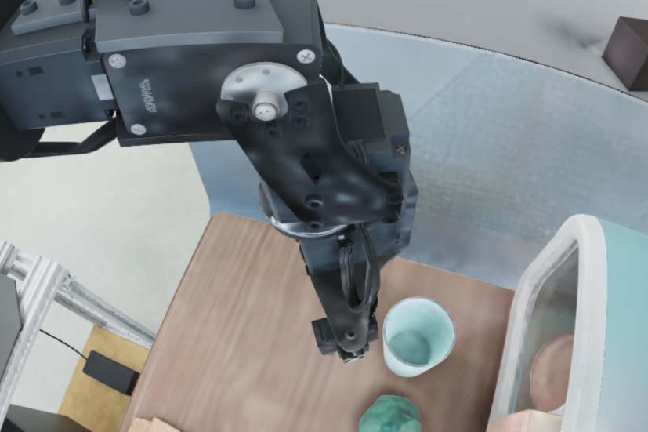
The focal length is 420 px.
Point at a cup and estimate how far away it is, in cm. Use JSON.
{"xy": [421, 326], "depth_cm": 31.8}
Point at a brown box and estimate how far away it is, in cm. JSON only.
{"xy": [646, 44], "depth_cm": 32.2}
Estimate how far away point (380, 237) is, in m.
0.169
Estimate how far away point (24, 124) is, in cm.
9.3
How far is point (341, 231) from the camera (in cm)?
14.8
